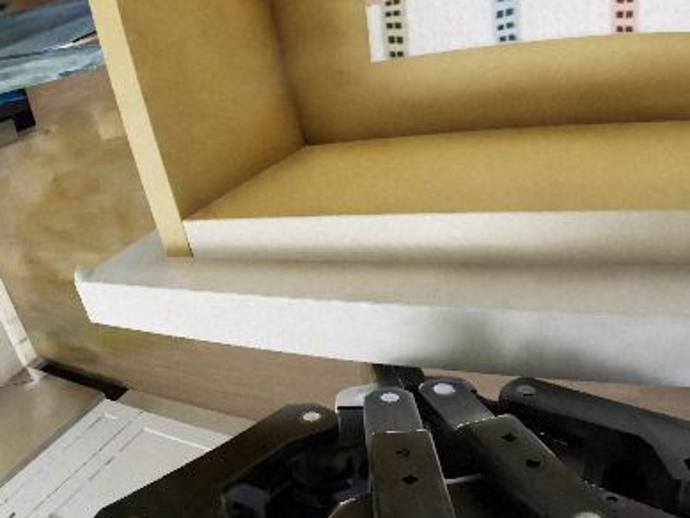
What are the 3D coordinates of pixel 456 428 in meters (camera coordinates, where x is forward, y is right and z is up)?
(0.105, 0.022, -0.033)

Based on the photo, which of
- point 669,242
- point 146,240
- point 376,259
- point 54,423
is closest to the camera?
point 669,242

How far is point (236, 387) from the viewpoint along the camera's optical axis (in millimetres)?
1631

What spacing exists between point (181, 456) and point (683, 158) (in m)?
1.62

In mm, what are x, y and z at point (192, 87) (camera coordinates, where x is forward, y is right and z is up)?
(188, -54, 61)

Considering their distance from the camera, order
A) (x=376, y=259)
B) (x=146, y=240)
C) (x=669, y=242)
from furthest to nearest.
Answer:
(x=146, y=240), (x=376, y=259), (x=669, y=242)

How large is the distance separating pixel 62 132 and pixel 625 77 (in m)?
1.62

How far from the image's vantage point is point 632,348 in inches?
4.31

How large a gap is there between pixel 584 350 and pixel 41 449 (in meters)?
1.95

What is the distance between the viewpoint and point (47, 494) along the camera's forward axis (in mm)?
1417

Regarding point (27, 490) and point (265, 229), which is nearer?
point (265, 229)

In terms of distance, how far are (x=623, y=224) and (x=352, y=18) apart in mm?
143

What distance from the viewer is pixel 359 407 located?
0.431 feet

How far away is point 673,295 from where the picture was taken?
0.355 ft

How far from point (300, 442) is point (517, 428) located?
42mm

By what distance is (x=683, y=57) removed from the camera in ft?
0.54

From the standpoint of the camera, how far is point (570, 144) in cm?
17.3

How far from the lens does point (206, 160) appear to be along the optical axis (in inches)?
7.73

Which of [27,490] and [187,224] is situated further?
[27,490]

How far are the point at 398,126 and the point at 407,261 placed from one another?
0.09 meters

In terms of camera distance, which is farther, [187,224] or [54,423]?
[54,423]

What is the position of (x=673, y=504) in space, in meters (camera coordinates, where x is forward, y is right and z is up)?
(0.086, 0.062, -0.046)

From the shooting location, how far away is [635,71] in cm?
17.4
